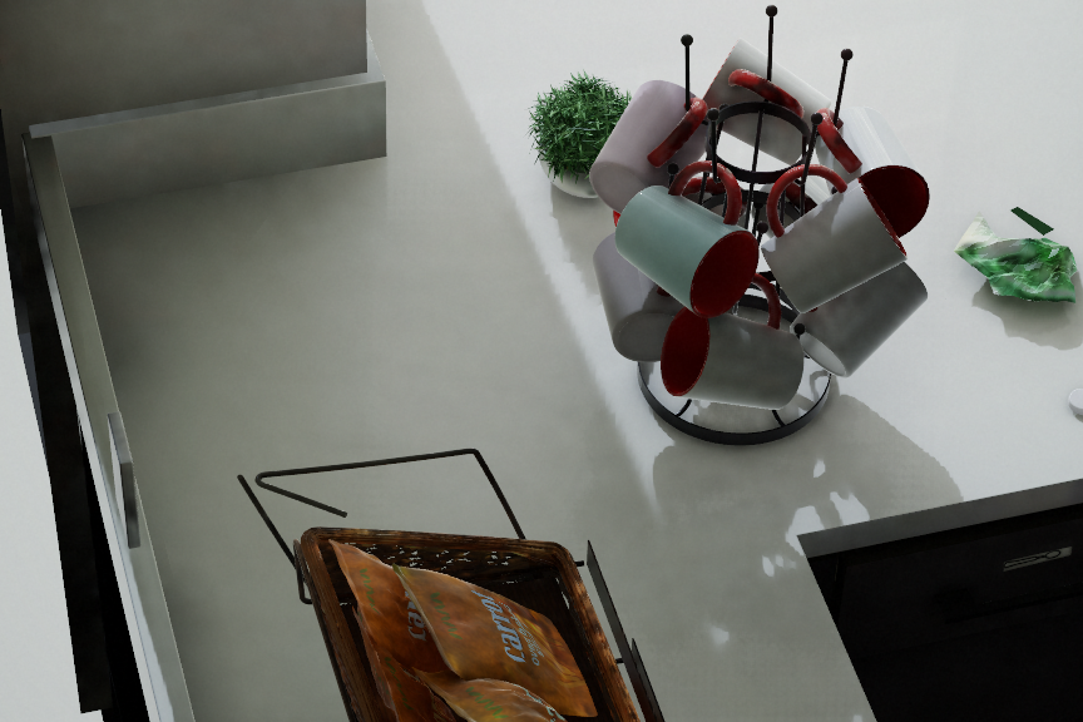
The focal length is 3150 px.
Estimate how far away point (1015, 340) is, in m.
3.16
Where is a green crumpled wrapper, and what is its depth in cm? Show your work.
Pixel: (1024, 277)
Edge pixels: (959, 241), (1073, 287)
Size in pixels = √((1073 − 959)² + (287 − 241)²) = 123 px
Actual size ≈ 12.6 cm
Depth = focal length × actual size / size in pixels = 3150 × 12.6 / 123 = 322.7 cm
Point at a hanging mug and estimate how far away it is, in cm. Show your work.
Pixel: (716, 261)
Edge pixels: (645, 189), (754, 275)
Size in pixels = √((754 − 645)² + (275 − 189)²) = 139 px
Actual size ≈ 12.7 cm
Depth = focal length × actual size / size in pixels = 3150 × 12.7 / 139 = 287.8 cm
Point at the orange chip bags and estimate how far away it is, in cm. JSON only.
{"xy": [493, 648], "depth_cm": 233.3}
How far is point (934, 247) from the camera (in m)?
3.24
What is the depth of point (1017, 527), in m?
3.05
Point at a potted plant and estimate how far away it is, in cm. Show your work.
Pixel: (563, 154)
Edge pixels: (553, 183), (590, 76)
Size in pixels = √((590 − 553)² + (183 − 76)²) = 113 px
Actual size ≈ 11.7 cm
Depth = focal length × actual size / size in pixels = 3150 × 11.7 / 113 = 326.2 cm
